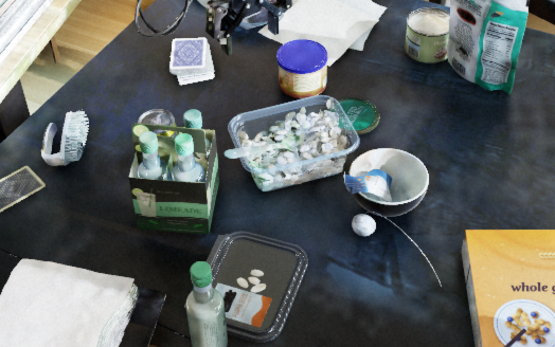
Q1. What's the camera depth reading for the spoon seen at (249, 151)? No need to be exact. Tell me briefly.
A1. Somewhere near 4 feet.

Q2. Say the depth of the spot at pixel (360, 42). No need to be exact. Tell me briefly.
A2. 5 feet from the camera.

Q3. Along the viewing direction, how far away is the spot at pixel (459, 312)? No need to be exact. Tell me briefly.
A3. Roughly 4 feet.

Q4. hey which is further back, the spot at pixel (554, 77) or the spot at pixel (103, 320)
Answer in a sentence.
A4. I'd go with the spot at pixel (554, 77).

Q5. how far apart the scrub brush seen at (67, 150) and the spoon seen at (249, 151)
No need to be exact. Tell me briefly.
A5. Somewhere around 1 foot.

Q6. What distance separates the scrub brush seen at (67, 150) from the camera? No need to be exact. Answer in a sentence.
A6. I'd estimate 5 feet.

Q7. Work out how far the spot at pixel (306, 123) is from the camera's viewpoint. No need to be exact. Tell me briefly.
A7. Around 5 feet.

